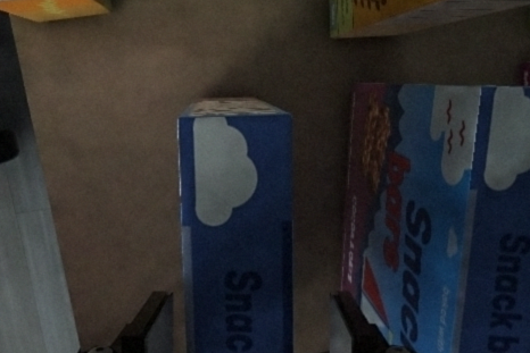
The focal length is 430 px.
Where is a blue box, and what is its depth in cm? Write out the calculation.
Location: (231, 338)
Opposite edges: (182, 241), (293, 240)
Span in pixels = √((293 − 182)² + (241 − 240)²) = 111 px
True span ≈ 3.7 cm
Depth = focal length × true span ÷ span in pixels = 430 × 3.7 ÷ 111 = 14.3 cm
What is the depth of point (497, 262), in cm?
15.4
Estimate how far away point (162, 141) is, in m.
0.272
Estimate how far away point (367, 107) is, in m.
0.248
